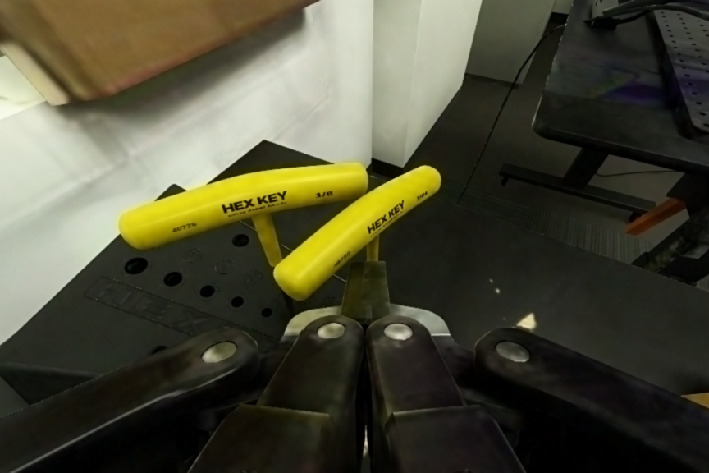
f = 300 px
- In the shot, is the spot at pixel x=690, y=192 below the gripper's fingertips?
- no
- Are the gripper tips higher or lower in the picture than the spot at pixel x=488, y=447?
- higher
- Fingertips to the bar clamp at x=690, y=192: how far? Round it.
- 17 inches
